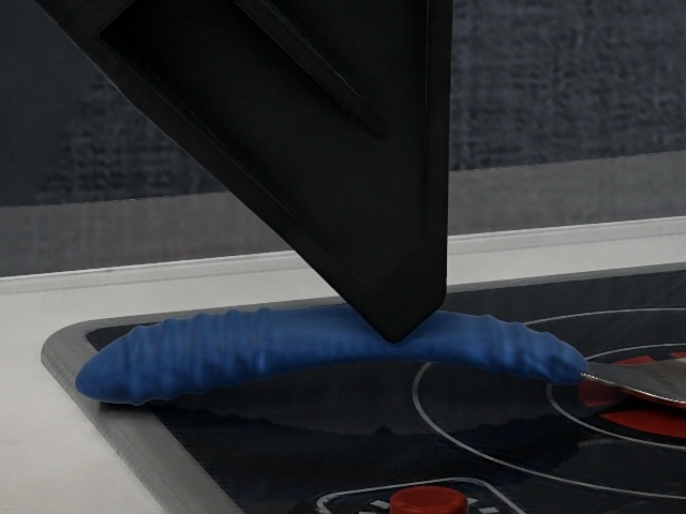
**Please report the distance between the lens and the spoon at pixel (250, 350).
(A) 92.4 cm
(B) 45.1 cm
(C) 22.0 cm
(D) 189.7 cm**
B

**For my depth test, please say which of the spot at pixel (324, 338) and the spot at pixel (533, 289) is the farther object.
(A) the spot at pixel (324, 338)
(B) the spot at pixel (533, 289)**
B

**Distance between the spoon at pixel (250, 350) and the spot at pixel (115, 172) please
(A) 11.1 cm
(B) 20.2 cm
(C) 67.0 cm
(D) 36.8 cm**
B

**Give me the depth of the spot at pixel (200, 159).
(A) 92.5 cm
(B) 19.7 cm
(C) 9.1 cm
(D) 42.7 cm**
D

